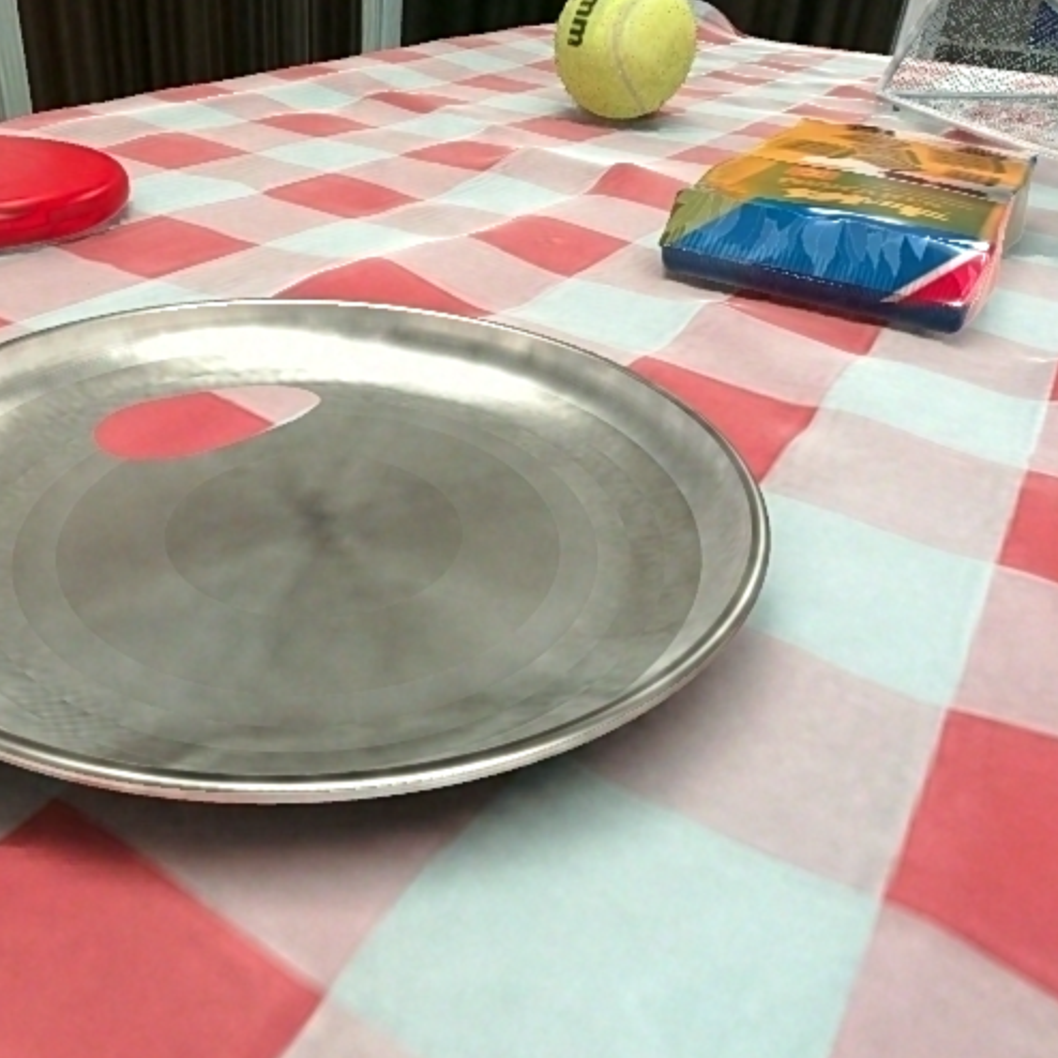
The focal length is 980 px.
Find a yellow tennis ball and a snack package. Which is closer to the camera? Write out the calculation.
Yellow tennis ball: at (609, 31), depth ≈ 43.7 cm
Snack package: at (917, 206), depth ≈ 27.1 cm
Comparison: 27.1 < 43.7
Closer: snack package
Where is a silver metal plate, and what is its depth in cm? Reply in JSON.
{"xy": [11, 581], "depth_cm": 14.2}
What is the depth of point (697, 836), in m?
0.11
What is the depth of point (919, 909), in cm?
10.2
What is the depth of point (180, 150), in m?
0.37
